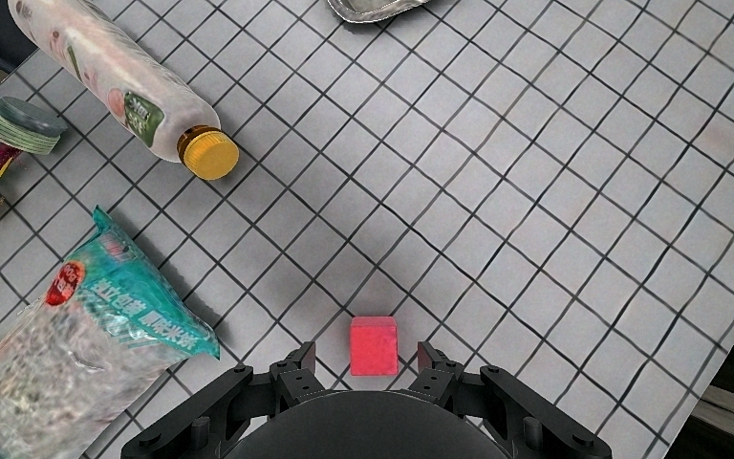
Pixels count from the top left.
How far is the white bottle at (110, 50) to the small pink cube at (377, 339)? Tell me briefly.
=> Approximately 12.1 inches.
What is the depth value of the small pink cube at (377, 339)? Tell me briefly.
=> That's 7.6 inches.
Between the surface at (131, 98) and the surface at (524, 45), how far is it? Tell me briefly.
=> Straight line: 14.1 inches.
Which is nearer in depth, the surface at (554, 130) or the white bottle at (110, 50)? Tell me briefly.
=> The white bottle at (110, 50) is nearer.
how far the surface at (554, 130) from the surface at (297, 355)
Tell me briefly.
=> I get 11.7 inches.
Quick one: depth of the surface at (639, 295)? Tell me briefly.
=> The depth is 9.0 inches.
